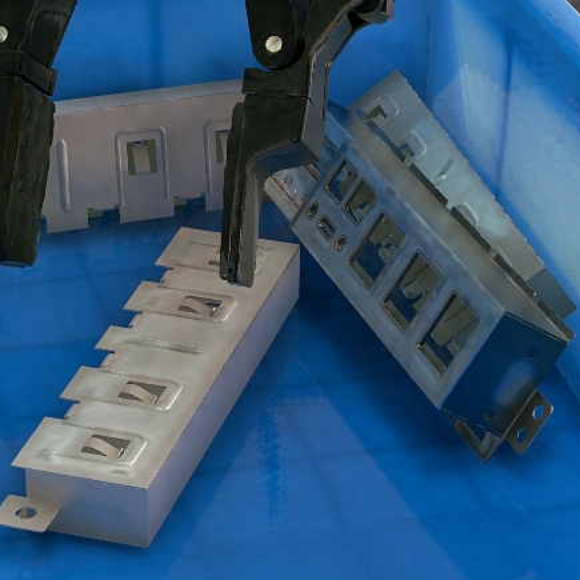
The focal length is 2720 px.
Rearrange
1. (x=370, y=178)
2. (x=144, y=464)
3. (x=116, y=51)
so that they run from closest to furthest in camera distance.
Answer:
1. (x=144, y=464)
2. (x=370, y=178)
3. (x=116, y=51)

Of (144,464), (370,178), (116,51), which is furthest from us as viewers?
(116,51)

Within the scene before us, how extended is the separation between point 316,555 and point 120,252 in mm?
141

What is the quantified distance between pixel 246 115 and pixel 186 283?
0.243 feet

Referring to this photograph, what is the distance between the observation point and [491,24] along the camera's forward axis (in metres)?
0.665

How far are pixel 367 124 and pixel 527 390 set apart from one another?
4.61 inches

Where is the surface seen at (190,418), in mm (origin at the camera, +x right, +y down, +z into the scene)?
(-21, 27, 580)

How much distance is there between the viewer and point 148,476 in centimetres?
55.9

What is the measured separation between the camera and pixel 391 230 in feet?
2.159

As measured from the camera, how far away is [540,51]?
2.080 feet

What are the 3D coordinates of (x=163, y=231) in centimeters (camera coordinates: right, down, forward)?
(-3.2, -1.5, 68.9)

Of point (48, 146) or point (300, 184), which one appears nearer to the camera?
point (48, 146)

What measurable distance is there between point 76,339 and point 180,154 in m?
0.068

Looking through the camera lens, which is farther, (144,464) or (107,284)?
(107,284)

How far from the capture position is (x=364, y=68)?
70.7 cm

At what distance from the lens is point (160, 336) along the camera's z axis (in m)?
0.611

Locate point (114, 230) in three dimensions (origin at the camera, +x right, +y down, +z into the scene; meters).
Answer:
(-0.045, -0.015, 0.689)

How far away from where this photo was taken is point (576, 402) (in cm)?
61.8

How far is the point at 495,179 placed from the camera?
2.205 feet

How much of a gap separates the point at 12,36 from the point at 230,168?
0.193 feet

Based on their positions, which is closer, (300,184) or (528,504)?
(528,504)

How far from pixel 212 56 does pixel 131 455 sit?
160mm

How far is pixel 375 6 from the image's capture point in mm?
572
